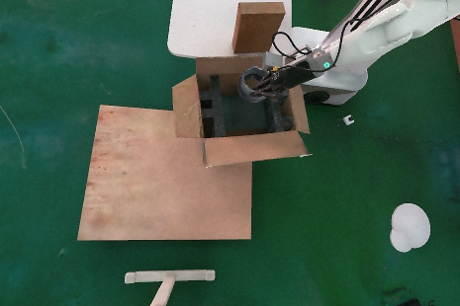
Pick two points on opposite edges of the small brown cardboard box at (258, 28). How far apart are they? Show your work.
True size ≈ 18.7 cm
Endpoints: (234, 28), (278, 28)
Apparent size = 278 − 234 = 44 px
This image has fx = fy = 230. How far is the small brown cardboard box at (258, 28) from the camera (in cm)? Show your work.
Depth = focal length × true size / apparent size = 230 × 18.7 / 44 = 97.8 cm
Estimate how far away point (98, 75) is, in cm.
164.7
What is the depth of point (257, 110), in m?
1.10
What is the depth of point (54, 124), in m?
1.53
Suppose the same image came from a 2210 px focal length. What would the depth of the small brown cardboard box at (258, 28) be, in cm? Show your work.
Depth = focal length × true size / apparent size = 2210 × 18.7 / 44 = 939.2 cm
